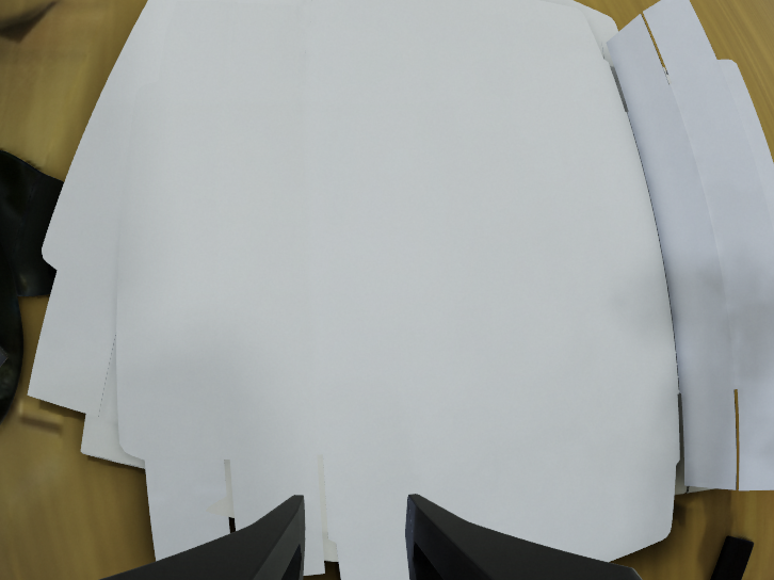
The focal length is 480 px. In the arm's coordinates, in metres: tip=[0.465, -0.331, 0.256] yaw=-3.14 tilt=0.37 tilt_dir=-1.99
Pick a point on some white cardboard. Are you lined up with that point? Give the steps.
White cardboard: at (476, 269)
Where the gripper would land: (295, 424)
Offset right in the image ≈ 0.156 m
Offset up in the image ≈ 0.131 m
Image right, in the arm's axes = (cos(yaw), sin(yaw)) = (cos(-3.14), sin(-3.14)) = (-1.000, -0.002)
Image up, in the arm's axes = (-sin(yaw), cos(yaw)) = (0.002, -1.000)
Move = offset right · image right + offset up · image up = 0.156 · (-1.000, -0.002) + 0.131 · (0.002, -1.000) = (-0.156, -0.131) m
Target = tip + move = (0.465, -0.331) + (-0.156, -0.131) = (0.309, -0.462) m
Distance to move = √((-0.156)² + (-0.131)²) = 0.204 m
Lined up (within 0.02 m)? 0.204 ≥ 0.02, so no
